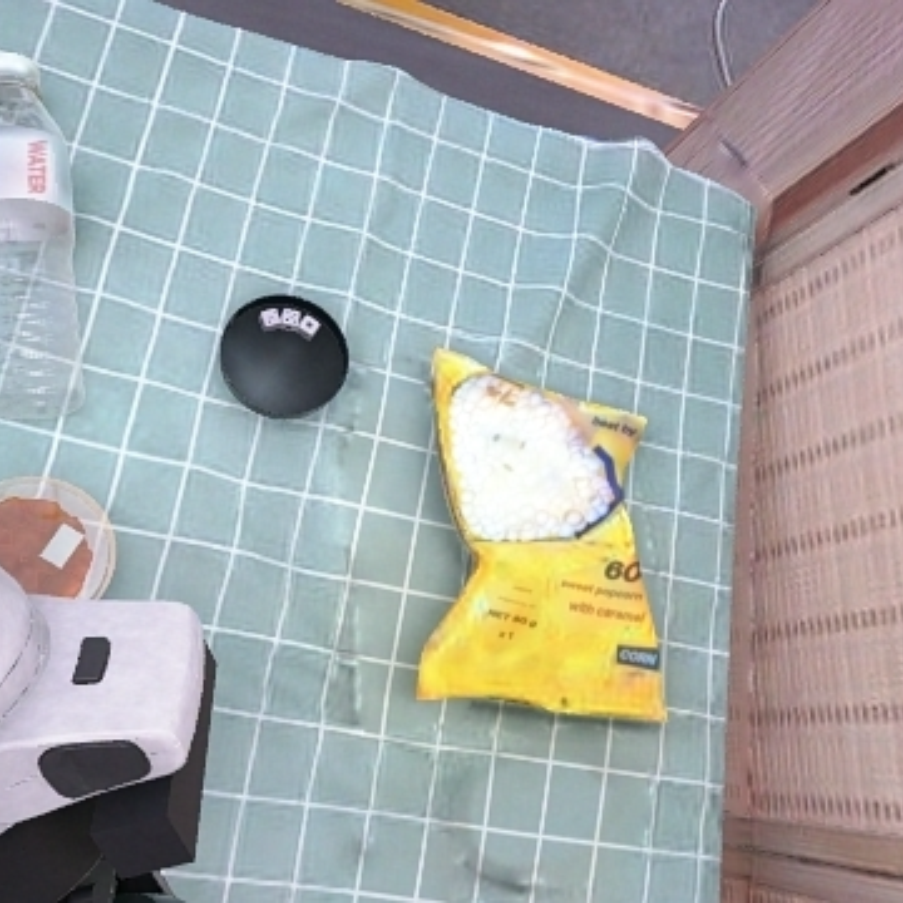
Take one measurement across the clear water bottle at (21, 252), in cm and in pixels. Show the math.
True size ≈ 21.0 cm
Opposite edges: (11, 75), (31, 418)
Size in pixels = √((31 - 11)² + (418 - 75)²) = 344 px
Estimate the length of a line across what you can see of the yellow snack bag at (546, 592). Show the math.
True size ≈ 21.5 cm
Opposite edges: (541, 706), (556, 394)
Size in pixels = √((556 - 541)² + (706 - 394)²) = 312 px
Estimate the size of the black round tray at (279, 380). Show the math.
True size ≈ 8.3 cm
Opposite edges: (221, 357), (348, 357)
Size in pixels = 348 - 221 = 127 px
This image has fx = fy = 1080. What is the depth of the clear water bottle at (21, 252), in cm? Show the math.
Depth = focal length · true size / size in pixels = 1080 · 21.0 / 344 = 65.9 cm
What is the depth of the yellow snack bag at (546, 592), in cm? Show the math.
Depth = focal length · true size / size in pixels = 1080 · 21.5 / 312 = 74.4 cm
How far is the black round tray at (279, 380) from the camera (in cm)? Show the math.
Depth = focal length · true size / size in pixels = 1080 · 8.3 / 127 = 70.6 cm
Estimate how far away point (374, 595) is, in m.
0.70
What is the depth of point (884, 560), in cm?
76.1
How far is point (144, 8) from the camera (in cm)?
74.6
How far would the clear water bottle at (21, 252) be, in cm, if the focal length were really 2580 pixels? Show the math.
Depth = focal length · true size / size in pixels = 2580 · 21.0 / 344 = 157.5 cm
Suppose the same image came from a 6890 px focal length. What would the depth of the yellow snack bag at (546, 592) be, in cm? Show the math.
Depth = focal length · true size / size in pixels = 6890 · 21.5 / 312 = 474.8 cm
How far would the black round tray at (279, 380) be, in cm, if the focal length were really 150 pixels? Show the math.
Depth = focal length · true size / size in pixels = 150 · 8.3 / 127 = 9.8 cm
